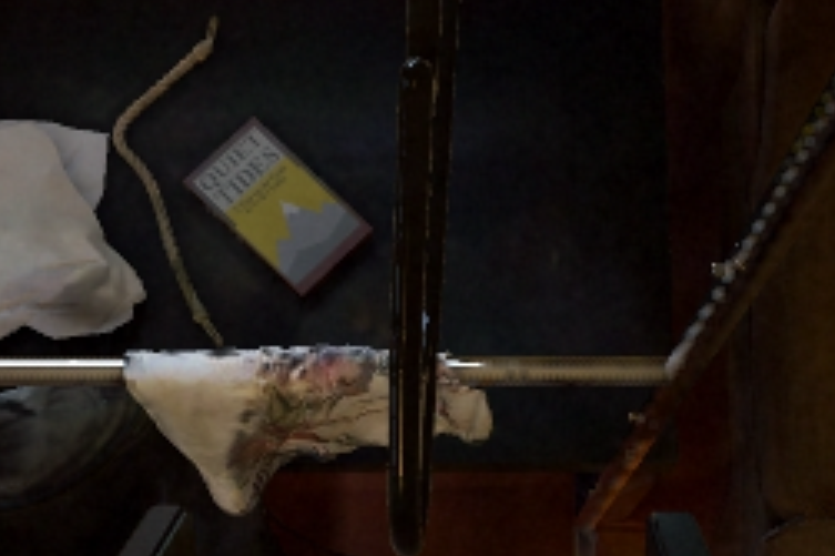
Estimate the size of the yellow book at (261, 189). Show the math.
Physical size ≈ 18.7 cm
Opposite edges: (219, 148), (339, 267)
Size in the image = √((339 − 219)² + (267 − 148)²) = 169 px
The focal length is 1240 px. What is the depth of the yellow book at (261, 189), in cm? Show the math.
Depth = focal length × physical size ÷ size in the image = 1240 × 18.7 ÷ 169 = 137.2 cm
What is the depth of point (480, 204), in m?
1.34
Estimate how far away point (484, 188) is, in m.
1.34
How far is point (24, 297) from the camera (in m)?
1.28
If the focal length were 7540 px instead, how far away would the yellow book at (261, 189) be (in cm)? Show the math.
Depth = focal length × physical size ÷ size in the image = 7540 × 18.7 ÷ 169 = 834.3 cm
